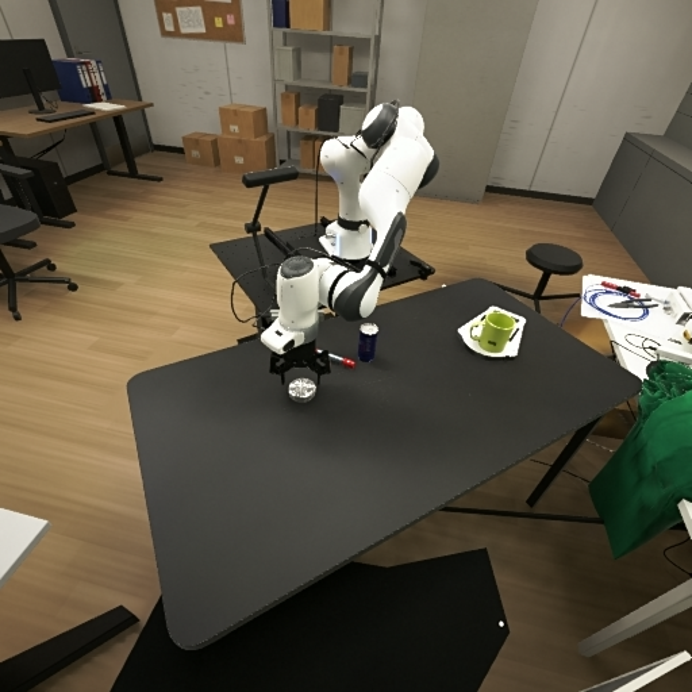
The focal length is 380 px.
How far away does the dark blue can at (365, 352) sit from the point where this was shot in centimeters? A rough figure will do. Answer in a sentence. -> Its depth is about 110 cm.
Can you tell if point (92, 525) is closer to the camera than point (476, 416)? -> nope
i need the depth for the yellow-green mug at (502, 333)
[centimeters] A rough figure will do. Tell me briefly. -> Roughly 110 cm.
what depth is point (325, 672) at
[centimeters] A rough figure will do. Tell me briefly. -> Roughly 68 cm.
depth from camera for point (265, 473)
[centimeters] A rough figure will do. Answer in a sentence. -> I'd say 84 cm.
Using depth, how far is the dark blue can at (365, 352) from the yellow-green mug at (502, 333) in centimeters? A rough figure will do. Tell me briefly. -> ~40 cm
